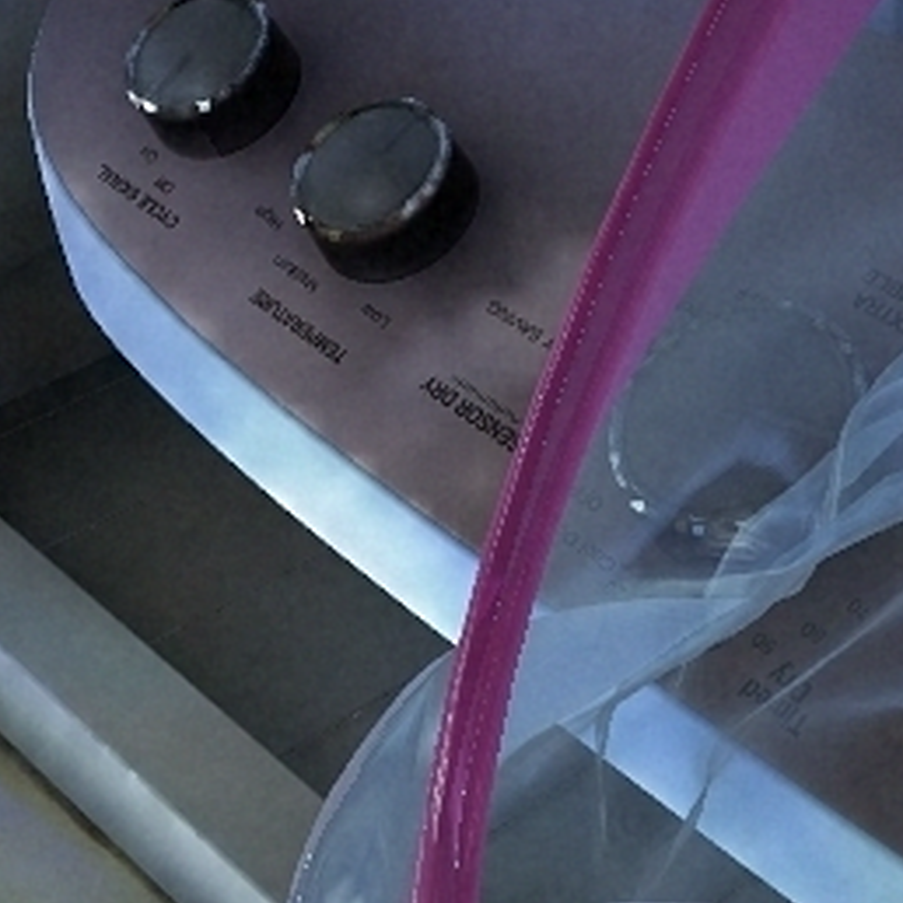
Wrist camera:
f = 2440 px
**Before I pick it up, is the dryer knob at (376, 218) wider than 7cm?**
no

